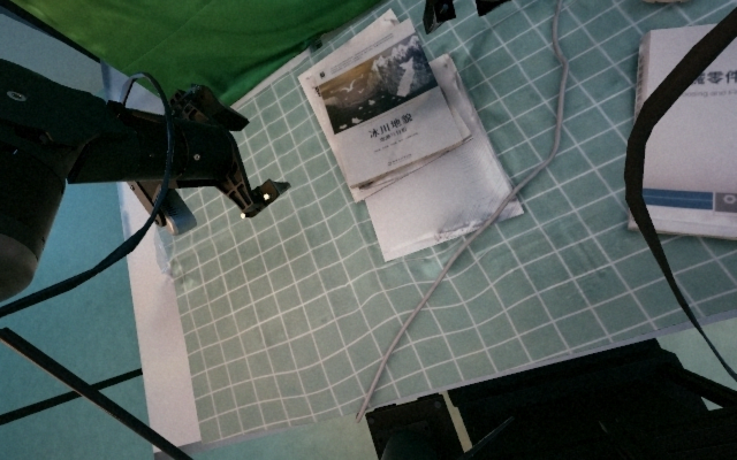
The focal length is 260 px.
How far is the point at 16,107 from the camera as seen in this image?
131 millimetres

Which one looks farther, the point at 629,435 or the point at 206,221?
the point at 206,221

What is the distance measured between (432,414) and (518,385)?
0.580 meters

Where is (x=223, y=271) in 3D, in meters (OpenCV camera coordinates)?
(-0.278, 0.081, 0.496)

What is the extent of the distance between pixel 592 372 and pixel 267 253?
90.9cm

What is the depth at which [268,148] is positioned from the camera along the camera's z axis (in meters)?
0.506

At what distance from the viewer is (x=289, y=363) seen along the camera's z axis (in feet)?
1.420

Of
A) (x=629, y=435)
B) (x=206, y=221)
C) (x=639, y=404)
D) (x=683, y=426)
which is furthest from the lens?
(x=639, y=404)

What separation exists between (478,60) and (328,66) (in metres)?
0.256

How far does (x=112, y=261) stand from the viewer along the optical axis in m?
0.140

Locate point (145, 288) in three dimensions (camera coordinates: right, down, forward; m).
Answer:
(-0.476, 0.124, 0.551)

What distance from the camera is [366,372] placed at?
1.295ft

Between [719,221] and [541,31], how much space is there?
33.5 cm

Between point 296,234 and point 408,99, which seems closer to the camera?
point 408,99

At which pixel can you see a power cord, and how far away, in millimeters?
[545,163], 358 millimeters

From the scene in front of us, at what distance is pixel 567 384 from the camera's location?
2.367 ft

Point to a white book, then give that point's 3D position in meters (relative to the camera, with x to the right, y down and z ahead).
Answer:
[479,189], at (0.164, -0.060, 0.381)

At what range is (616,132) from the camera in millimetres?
344

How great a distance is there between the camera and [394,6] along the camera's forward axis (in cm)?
46.6
